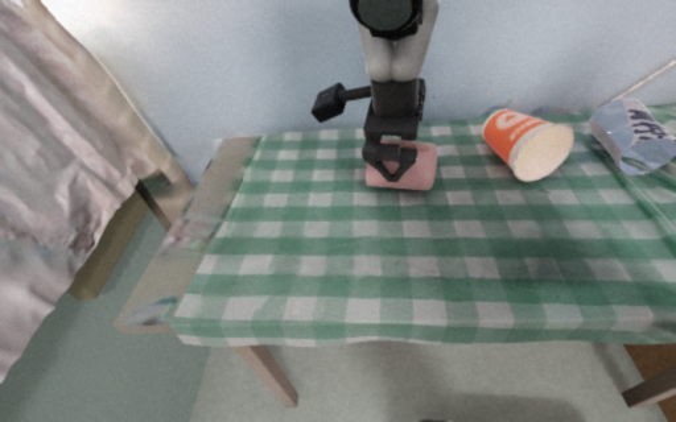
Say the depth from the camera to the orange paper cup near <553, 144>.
49.2cm
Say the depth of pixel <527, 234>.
42.9cm
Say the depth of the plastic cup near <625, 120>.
47.6cm
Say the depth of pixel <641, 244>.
40.0cm
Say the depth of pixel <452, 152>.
56.2cm
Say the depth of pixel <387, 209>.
48.3cm
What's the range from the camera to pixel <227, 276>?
42.5cm
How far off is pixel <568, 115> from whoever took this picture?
60.5cm
